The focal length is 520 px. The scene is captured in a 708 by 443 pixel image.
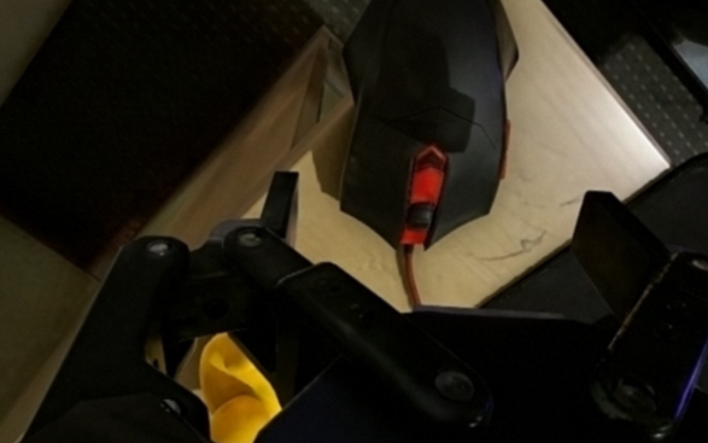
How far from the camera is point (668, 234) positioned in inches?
10.03

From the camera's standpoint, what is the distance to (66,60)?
955mm

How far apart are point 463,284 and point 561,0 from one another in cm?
83.1

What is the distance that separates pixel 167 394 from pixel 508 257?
8.46 inches

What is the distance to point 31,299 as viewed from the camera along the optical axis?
3.114 feet

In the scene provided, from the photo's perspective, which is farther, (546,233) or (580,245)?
(546,233)

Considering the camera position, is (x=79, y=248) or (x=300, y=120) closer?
(x=300, y=120)

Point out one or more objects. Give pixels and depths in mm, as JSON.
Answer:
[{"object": "mouse", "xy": [431, 98], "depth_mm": 185}]

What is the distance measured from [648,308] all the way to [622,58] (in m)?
1.029

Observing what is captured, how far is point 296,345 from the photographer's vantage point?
0.323ft

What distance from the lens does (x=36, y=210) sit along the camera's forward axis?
42.54 inches

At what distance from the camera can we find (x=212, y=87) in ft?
3.229

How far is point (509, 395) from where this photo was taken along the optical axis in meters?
0.084

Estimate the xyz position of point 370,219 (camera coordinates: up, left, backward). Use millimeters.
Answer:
(1, -7, -234)

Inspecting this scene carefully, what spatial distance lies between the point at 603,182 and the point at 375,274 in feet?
0.380

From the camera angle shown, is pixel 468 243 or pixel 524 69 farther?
pixel 468 243

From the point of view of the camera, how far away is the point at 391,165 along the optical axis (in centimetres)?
20.4

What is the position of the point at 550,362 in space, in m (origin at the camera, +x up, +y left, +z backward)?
(-0.024, -0.033, -0.091)
